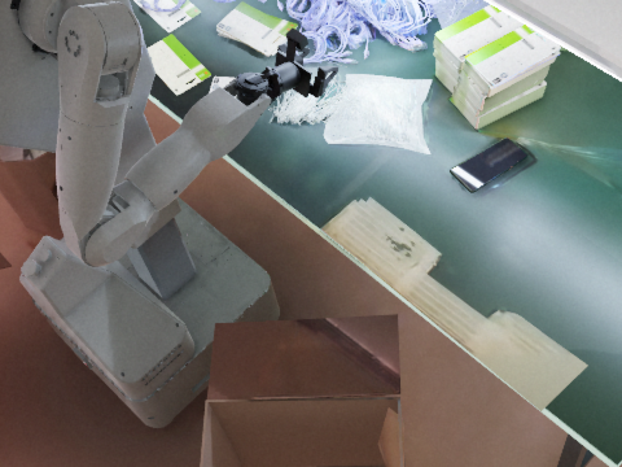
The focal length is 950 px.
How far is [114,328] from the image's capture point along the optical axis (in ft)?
7.782

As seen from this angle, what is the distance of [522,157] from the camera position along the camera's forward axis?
2.100 meters

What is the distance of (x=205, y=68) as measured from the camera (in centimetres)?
235.3

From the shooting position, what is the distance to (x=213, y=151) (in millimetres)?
1947

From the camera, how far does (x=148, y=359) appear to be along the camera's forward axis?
2386 mm

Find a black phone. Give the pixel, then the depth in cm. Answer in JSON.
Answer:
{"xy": [480, 166], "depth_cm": 210.1}

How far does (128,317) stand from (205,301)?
10.29 inches

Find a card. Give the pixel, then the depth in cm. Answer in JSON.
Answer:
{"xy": [171, 68], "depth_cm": 236.6}

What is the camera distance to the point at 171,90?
91.69 inches

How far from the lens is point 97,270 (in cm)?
232.9

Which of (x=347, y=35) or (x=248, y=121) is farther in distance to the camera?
(x=347, y=35)

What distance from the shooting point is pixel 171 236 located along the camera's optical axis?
2.445 metres

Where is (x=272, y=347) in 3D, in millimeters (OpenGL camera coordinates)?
(-90, -268, -2251)

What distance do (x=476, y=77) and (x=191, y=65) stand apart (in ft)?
2.383

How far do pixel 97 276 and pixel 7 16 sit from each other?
852 mm

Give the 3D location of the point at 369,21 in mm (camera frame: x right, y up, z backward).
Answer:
(144, 517, -2316)

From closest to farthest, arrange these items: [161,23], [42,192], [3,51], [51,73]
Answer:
[3,51] → [51,73] → [161,23] → [42,192]

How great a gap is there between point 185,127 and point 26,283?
817 millimetres

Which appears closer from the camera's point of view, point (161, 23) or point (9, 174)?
point (161, 23)
